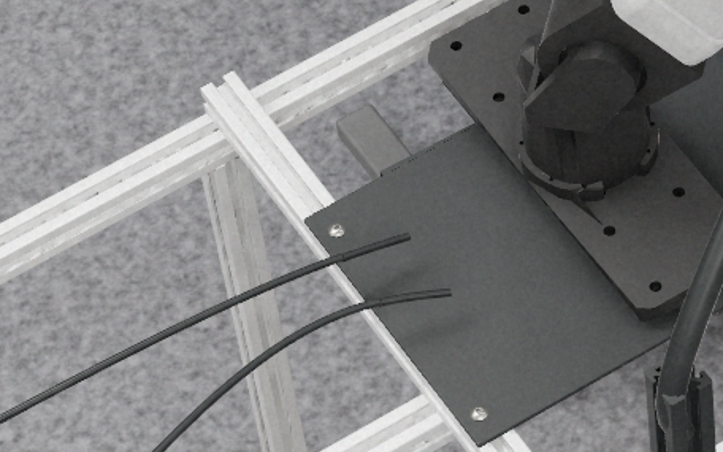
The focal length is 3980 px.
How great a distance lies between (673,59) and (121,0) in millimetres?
1127

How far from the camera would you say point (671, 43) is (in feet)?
5.93

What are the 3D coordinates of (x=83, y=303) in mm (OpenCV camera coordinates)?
(-191, 53, 2736)

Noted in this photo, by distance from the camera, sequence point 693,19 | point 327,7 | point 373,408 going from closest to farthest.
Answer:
point 693,19 < point 373,408 < point 327,7

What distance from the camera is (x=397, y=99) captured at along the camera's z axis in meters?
2.81

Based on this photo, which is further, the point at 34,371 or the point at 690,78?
the point at 34,371

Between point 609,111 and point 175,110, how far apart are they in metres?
1.01

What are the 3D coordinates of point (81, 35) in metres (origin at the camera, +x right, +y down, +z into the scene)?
(-0.202, -0.137, 2.879)

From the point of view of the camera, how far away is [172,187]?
6.624 feet

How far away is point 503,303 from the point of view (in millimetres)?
1907

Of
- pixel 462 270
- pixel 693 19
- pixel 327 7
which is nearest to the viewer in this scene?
pixel 693 19

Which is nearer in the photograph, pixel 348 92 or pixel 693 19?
pixel 693 19

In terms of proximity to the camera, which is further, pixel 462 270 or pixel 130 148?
pixel 130 148

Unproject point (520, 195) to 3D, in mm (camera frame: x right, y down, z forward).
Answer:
(78, -15, 1945)

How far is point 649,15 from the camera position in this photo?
1796 mm

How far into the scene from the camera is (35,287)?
108.21 inches

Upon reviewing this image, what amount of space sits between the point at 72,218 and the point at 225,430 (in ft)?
2.25

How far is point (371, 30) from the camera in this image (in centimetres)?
204.6

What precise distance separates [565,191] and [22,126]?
97.9 cm

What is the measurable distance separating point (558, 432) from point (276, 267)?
0.792ft

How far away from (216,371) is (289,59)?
10.69 inches

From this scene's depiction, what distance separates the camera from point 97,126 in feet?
9.28

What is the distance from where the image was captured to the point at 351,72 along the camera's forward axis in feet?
6.67
